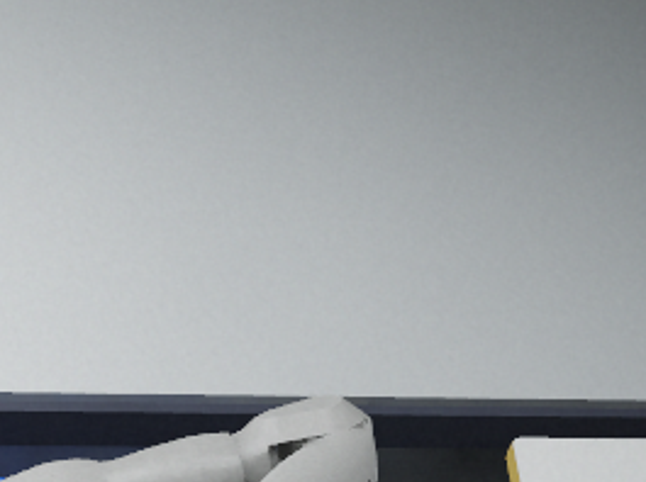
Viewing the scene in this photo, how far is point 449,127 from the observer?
277.7 cm

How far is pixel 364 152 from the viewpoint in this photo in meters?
2.707

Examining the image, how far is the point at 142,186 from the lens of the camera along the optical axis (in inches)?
101.40

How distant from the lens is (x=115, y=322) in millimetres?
2407

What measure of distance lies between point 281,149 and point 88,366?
0.526 meters

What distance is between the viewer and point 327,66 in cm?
281.2

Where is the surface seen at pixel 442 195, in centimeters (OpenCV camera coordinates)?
(19.0, -7.1, 267.9)

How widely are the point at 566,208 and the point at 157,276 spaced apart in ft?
2.257

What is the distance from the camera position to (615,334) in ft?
8.418

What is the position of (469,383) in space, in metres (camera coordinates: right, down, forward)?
(0.214, 0.209, 2.456)

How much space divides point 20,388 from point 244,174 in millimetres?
532

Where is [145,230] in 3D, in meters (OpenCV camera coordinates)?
(-0.266, -0.016, 2.523)

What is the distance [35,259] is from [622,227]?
0.938 metres

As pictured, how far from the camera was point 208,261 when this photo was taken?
2508mm

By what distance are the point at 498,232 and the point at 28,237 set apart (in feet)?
2.396

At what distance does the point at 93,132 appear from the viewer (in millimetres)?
2625

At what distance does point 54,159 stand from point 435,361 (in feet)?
2.150

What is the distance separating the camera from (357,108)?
2.765m
